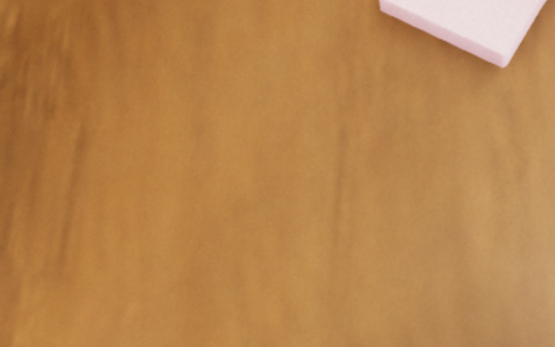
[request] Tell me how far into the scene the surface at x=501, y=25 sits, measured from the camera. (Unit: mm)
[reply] ~295 mm
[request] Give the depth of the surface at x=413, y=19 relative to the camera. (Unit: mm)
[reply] ~304 mm
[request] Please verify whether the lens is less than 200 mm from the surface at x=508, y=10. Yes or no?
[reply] no
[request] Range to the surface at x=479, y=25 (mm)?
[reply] ~296 mm
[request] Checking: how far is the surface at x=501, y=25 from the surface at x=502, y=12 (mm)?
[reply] ~4 mm
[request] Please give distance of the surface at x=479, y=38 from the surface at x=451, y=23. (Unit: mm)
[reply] ~9 mm
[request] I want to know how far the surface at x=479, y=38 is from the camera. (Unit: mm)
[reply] ~295 mm
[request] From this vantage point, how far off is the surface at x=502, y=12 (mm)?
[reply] ~296 mm
